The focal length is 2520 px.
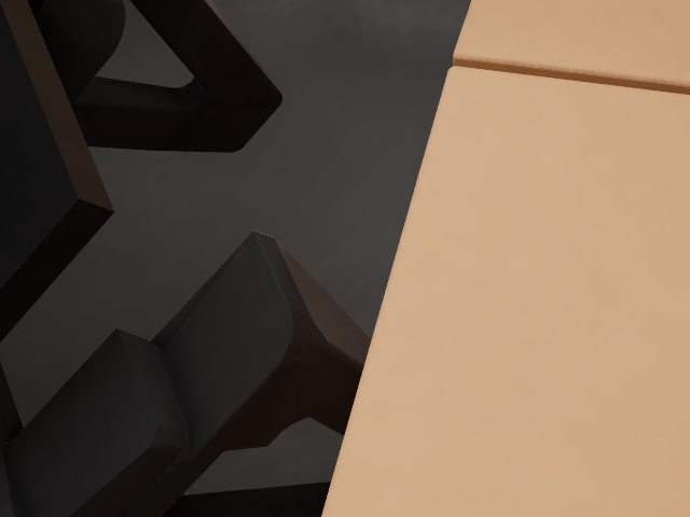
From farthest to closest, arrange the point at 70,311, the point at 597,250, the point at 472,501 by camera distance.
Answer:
the point at 70,311 → the point at 597,250 → the point at 472,501

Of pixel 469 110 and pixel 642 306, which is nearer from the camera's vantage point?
pixel 642 306

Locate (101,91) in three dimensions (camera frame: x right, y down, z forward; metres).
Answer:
(-0.042, -0.029, 0.438)

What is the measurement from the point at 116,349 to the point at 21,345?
0.192 metres

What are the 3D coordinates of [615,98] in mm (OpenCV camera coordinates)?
(33, -20, 310)

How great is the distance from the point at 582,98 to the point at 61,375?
0.749 ft

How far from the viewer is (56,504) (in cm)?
33.4

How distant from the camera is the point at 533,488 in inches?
10.64

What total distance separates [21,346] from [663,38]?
0.235 metres

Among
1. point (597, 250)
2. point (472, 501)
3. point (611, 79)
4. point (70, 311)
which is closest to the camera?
point (472, 501)

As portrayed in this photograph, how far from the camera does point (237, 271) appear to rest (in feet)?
1.085

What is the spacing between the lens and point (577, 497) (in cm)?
26.9

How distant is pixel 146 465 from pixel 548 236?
0.215 feet

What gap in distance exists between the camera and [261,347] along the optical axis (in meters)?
0.323

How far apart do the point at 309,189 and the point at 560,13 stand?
22.9cm

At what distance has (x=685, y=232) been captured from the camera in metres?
0.294

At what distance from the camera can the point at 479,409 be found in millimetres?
278

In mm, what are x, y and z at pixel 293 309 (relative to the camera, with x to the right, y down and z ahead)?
(-7, 7, 322)

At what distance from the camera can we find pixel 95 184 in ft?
1.039

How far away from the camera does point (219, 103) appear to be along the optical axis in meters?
0.444

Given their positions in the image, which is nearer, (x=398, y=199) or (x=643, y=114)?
(x=643, y=114)

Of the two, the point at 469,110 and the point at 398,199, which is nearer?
the point at 469,110
